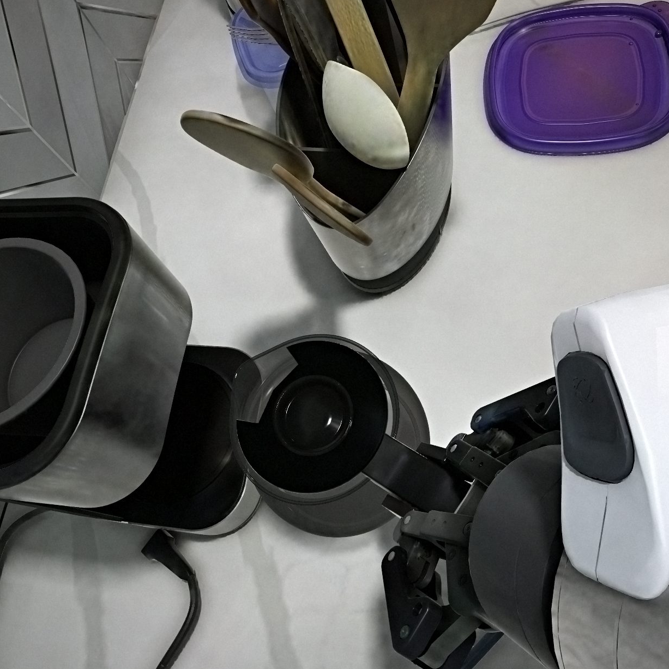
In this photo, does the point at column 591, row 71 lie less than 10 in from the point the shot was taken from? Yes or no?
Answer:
no
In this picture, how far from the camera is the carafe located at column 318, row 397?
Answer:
It's about 13.9 in away.
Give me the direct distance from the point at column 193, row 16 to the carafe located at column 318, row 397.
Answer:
That's roughly 22.6 in.
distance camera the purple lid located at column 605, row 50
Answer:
The camera is 22.3 in from the purple lid located at column 605, row 50.
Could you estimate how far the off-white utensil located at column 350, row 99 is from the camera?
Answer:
That's 14.5 in.
